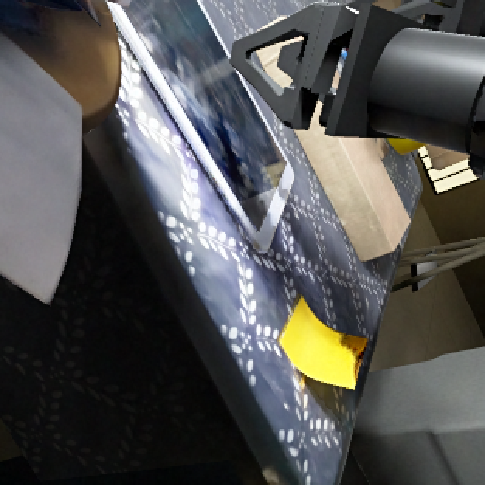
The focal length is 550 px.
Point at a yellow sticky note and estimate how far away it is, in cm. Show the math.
Location: (306, 340)
Endpoints: (288, 325), (359, 371)
Size in pixels = sqrt((359 - 288)**2 + (371 - 325)**2) = 85 px
Real size ~ 6.8 cm
Distance = focal length * real size / size in pixels = 550 * 6.8 / 85 = 44.0 cm
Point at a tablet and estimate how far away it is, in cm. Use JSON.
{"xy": [222, 95], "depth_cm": 45.5}
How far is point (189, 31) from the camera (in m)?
0.44
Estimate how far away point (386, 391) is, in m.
0.83
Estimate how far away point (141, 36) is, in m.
0.37
